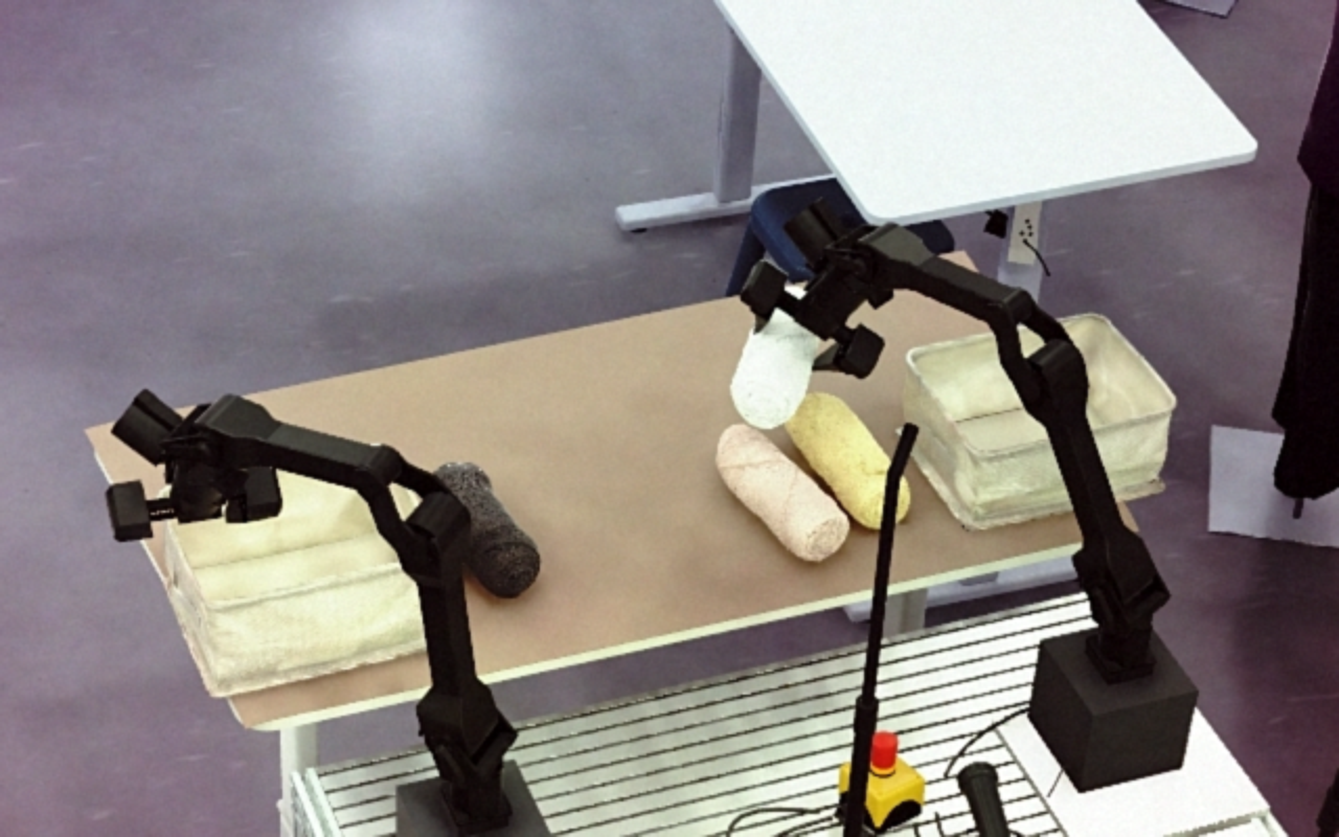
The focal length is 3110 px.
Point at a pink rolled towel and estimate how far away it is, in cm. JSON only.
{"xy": [756, 478], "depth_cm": 384.5}
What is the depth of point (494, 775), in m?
3.380
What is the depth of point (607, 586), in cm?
375.8
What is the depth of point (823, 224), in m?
3.693
